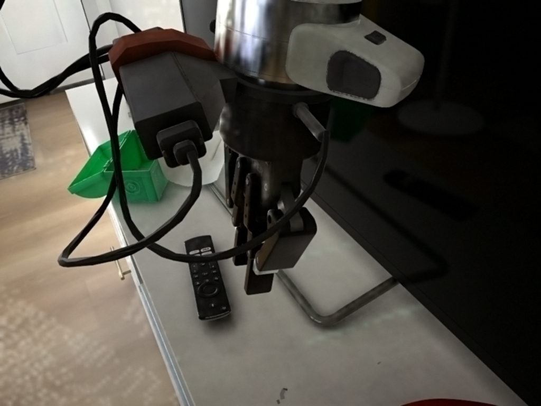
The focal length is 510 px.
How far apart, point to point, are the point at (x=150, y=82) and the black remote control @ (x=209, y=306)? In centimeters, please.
38 cm
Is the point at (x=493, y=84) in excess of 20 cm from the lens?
yes
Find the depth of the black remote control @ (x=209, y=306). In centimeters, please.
60 cm
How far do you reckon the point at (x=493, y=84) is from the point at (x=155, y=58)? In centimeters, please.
25 cm
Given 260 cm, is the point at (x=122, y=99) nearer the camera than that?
yes
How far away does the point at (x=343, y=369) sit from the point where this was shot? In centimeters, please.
54 cm
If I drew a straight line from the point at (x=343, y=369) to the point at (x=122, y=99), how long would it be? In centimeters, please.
89 cm
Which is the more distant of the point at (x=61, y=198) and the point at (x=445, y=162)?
the point at (x=61, y=198)
